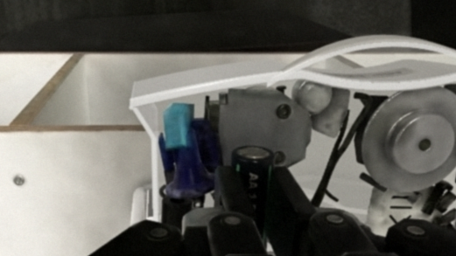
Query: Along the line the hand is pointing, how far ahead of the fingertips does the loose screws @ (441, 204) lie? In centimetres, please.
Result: 3.5cm
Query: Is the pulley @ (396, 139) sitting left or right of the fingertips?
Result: right
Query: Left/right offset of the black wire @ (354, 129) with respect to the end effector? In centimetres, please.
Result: 4.8cm right
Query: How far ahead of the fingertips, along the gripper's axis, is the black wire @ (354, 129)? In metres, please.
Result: 0.036m
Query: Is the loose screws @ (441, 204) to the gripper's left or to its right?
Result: right
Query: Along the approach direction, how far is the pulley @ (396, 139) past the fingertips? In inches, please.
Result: 1.1in
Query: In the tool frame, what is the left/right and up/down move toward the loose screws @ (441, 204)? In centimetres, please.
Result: 9.1cm right, 2.4cm down
